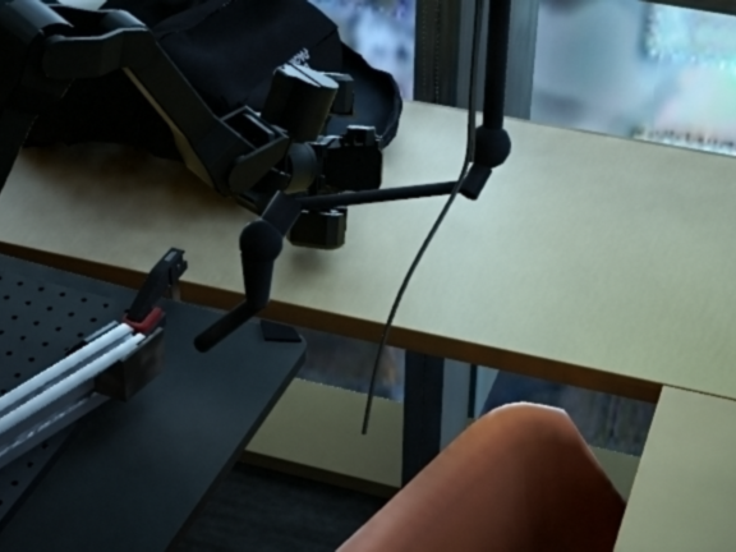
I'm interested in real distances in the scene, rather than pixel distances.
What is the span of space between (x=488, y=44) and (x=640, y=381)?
0.436 metres

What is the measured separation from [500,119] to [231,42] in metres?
0.577

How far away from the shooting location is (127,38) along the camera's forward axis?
1.327 m

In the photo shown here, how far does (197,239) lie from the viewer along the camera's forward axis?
1.685 meters

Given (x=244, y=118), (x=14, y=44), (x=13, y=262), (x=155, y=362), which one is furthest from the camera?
(x=13, y=262)

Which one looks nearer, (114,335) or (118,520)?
(118,520)

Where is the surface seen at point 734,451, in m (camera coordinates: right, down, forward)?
(0.339, 0.163, 1.412)

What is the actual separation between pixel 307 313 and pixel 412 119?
0.409 meters

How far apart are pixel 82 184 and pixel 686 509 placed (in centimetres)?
81.0

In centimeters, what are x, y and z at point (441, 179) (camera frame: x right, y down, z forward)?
(8.6, -11.3, 179.0)

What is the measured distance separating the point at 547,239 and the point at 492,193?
108mm

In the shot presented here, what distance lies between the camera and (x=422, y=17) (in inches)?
75.57

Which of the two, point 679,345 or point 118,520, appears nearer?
point 118,520

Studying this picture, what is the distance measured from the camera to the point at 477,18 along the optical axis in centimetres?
117.4

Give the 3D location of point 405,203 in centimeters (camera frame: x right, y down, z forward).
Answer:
(4.3, -8.3, 174.7)

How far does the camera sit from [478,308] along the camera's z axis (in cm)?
158.7

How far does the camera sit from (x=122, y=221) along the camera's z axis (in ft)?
5.618

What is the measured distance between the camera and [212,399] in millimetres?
1445

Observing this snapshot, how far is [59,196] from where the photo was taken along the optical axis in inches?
69.05

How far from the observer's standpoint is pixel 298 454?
246.1 centimetres

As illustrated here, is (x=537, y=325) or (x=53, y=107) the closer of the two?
(x=537, y=325)

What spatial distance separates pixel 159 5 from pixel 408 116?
13.97 inches

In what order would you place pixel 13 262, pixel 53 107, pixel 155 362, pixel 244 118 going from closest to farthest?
1. pixel 155 362
2. pixel 244 118
3. pixel 13 262
4. pixel 53 107
